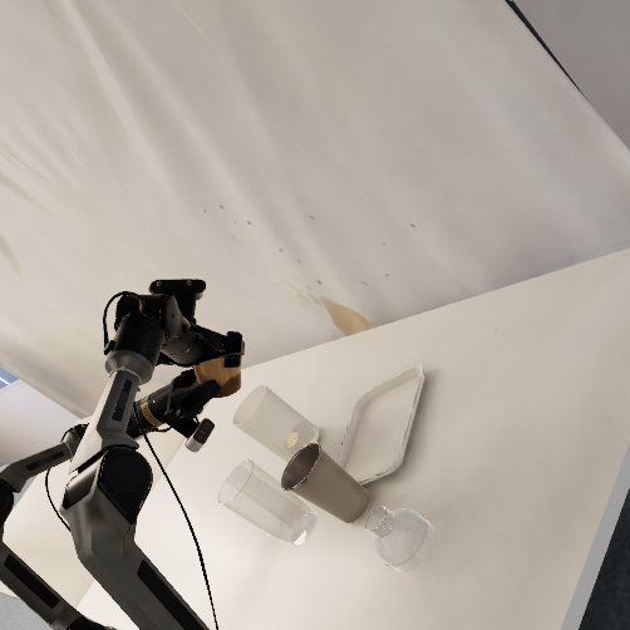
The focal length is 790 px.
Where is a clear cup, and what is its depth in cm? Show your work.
Location: (247, 485)
Edge pixels: (228, 476), (311, 535)
Size in the image = √((311 - 228)² + (535 - 476)²) = 102 px
True size ≈ 17.0 cm
Distance from the camera = focal length × true size / size in the image = 790 × 17.0 / 102 = 131.7 cm
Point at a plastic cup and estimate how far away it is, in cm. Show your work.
Location: (282, 433)
Edge pixels: (260, 444), (291, 406)
Size in the image = √((291 - 260)² + (444 - 406)²) = 49 px
True size ≈ 9.2 cm
Distance from the camera = focal length × true size / size in the image = 790 × 9.2 / 49 = 148.3 cm
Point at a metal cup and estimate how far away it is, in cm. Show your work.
Location: (321, 471)
Edge pixels: (292, 457), (355, 520)
Size in the image = √((355 - 292)² + (520 - 457)²) = 89 px
True size ≈ 14.2 cm
Distance from the camera = focal length × true size / size in the image = 790 × 14.2 / 89 = 126.0 cm
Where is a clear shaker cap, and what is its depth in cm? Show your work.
Location: (405, 552)
Edge pixels: (366, 521), (429, 552)
Size in the image = √((429 - 366)² + (552 - 521)²) = 70 px
True size ≈ 9.5 cm
Distance from the camera = focal length × true size / size in the image = 790 × 9.5 / 70 = 107.2 cm
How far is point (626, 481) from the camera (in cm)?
92.0
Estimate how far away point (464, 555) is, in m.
1.018
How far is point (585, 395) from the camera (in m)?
1.039
